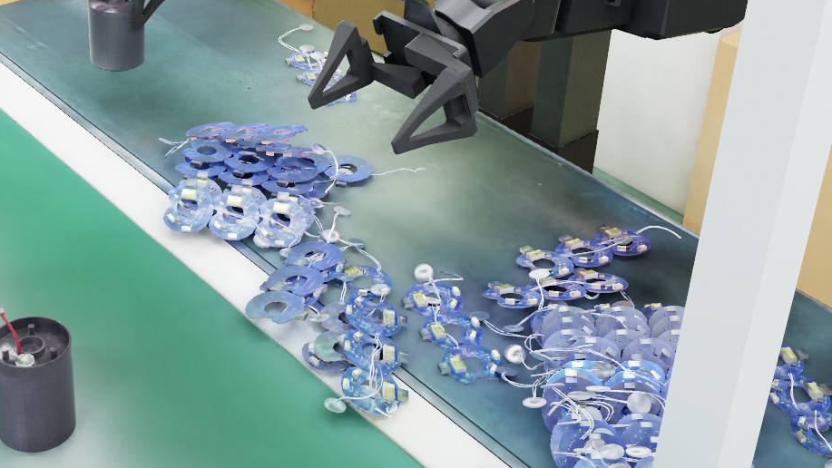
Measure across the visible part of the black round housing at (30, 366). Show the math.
Actual size ≈ 9.8 cm
Endpoints: (28, 316), (36, 452)
Size in the image = √((36 - 28)² + (452 - 316)²) = 136 px
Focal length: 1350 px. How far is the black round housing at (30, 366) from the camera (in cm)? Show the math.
Distance from the camera = focal length · actual size / size in the image = 1350 · 9.8 / 136 = 97.3 cm
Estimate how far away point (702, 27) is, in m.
1.343
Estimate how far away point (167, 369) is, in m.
1.075
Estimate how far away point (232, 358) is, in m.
1.089
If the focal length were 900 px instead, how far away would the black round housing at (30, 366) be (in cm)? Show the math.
Distance from the camera = focal length · actual size / size in the image = 900 · 9.8 / 136 = 64.9 cm
